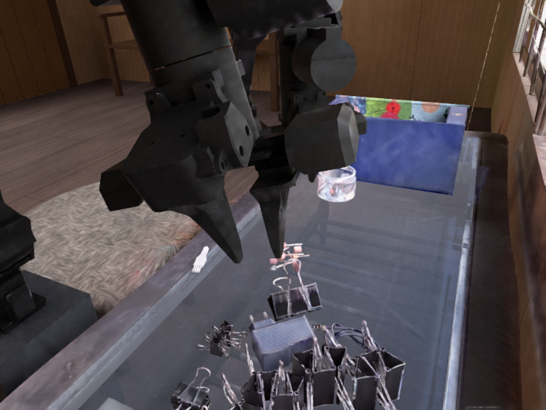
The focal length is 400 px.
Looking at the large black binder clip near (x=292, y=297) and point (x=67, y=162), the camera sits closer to the large black binder clip near (x=292, y=297).
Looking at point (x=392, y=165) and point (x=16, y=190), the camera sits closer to point (x=392, y=165).
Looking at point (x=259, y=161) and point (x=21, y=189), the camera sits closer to point (x=259, y=161).
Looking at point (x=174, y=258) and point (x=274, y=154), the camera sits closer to point (x=274, y=154).
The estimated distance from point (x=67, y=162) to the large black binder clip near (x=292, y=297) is 1.970m.
